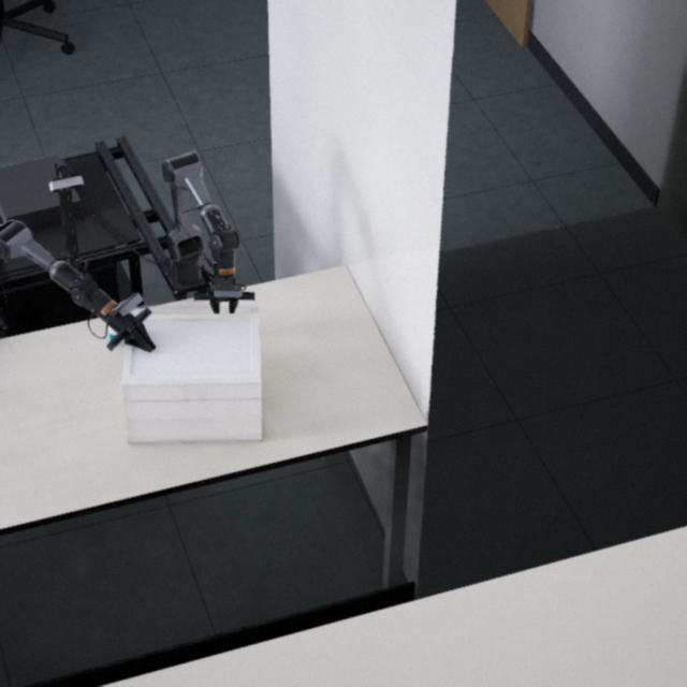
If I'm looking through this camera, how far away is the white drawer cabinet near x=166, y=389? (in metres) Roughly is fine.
about 4.0 m
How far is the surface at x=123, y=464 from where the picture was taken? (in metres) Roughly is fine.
about 4.1 m
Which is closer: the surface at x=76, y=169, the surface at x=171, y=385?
the surface at x=171, y=385
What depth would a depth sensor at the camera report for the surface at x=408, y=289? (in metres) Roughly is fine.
about 4.1 m
